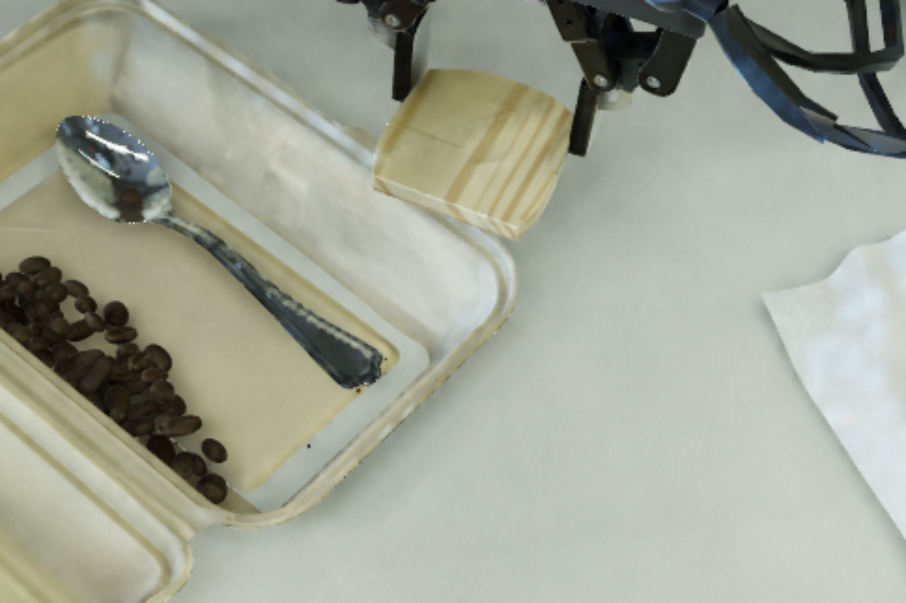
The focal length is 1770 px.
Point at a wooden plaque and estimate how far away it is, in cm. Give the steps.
Location: (475, 168)
Opposite edges: (392, 116), (558, 177)
Apparent size = √((558 - 392)² + (177 - 116)²) = 177 px
True size ≈ 6.5 cm
Distance = focal length × true size / apparent size = 1770 × 6.5 / 177 = 65.0 cm
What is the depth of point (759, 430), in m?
0.668
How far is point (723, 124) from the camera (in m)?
0.773
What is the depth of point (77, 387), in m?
0.649
